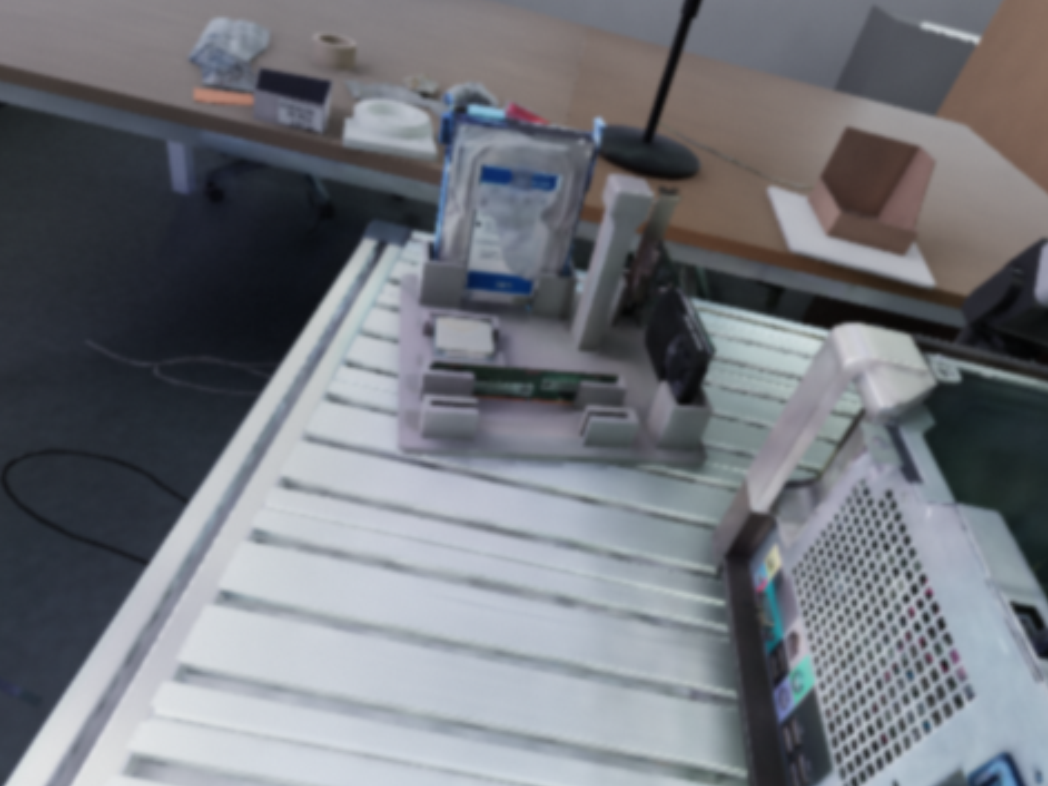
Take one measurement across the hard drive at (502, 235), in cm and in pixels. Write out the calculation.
True span ≈ 14.7 cm
Edges: (492, 302), (522, 120)
Apparent span = √((522 − 492)² + (302 − 120)²) = 184 px
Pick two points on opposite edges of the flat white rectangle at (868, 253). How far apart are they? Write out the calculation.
True span ≈ 26.0 cm
Edges: (774, 213), (936, 282)
Apparent span = √((936 − 774)² + (282 − 213)²) = 176 px
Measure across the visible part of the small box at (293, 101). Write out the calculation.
True span ≈ 10.3 cm
Edges: (253, 94), (328, 108)
Apparent span = √((328 − 253)² + (108 − 94)²) = 76 px
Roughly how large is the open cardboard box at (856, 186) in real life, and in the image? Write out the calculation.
True span ≈ 16.5 cm
Edges: (818, 176), (921, 203)
Apparent span = √((921 − 818)² + (203 − 176)²) = 106 px
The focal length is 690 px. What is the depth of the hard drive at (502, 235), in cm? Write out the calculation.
Distance = focal length × true span / apparent span = 690 × 14.7 / 184 = 55.1 cm
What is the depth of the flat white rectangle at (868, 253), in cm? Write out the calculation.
Distance = focal length × true span / apparent span = 690 × 26.0 / 176 = 101.9 cm
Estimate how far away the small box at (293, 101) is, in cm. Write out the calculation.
Distance = focal length × true span / apparent span = 690 × 10.3 / 76 = 93.5 cm
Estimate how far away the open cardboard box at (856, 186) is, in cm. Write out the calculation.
Distance = focal length × true span / apparent span = 690 × 16.5 / 106 = 107.4 cm
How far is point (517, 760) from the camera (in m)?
0.32
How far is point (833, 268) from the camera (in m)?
1.03
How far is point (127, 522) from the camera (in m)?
1.30
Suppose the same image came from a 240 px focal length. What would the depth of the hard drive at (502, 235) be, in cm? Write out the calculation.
Distance = focal length × true span / apparent span = 240 × 14.7 / 184 = 19.2 cm
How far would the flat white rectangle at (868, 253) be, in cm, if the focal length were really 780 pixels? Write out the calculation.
Distance = focal length × true span / apparent span = 780 × 26.0 / 176 = 115.2 cm
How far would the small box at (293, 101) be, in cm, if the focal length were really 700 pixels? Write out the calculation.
Distance = focal length × true span / apparent span = 700 × 10.3 / 76 = 94.9 cm
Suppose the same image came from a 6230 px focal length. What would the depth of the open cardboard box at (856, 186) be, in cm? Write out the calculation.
Distance = focal length × true span / apparent span = 6230 × 16.5 / 106 = 969.8 cm
